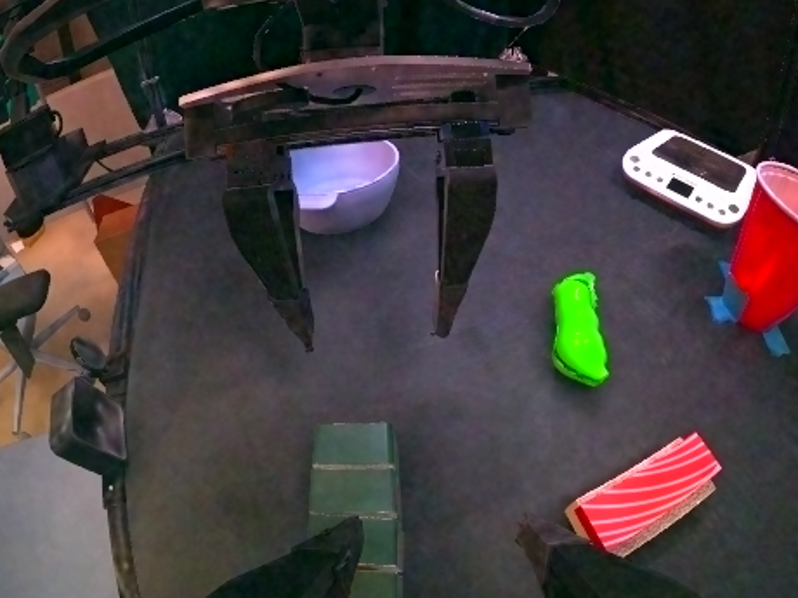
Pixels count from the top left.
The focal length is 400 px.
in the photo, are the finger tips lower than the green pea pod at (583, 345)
Yes

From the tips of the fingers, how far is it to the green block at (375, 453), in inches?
2.0 in

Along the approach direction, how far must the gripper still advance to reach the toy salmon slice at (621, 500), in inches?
0.8 in

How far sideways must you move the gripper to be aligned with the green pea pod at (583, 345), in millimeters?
Right 81 mm

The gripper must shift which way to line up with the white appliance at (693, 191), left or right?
Right

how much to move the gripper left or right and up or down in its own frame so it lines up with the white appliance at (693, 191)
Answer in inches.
Right 10.6 in; up 5.2 in

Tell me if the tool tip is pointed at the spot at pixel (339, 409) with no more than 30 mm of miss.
No

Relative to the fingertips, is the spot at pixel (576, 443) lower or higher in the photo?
Higher

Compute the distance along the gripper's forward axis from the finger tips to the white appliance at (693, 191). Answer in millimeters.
251 mm

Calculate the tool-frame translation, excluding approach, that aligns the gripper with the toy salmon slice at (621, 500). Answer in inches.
Right 3.2 in; down 0.7 in

